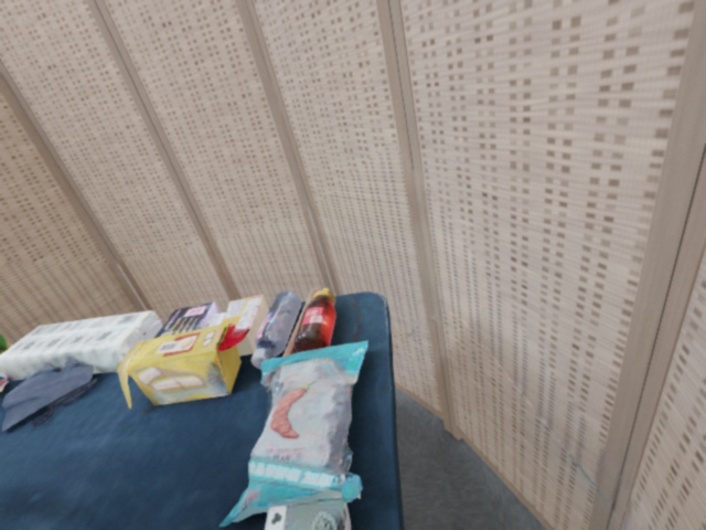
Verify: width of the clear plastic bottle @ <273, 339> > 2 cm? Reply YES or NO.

YES

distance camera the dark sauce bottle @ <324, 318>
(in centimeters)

57.9 cm

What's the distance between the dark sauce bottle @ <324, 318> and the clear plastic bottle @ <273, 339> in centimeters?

9.1 cm

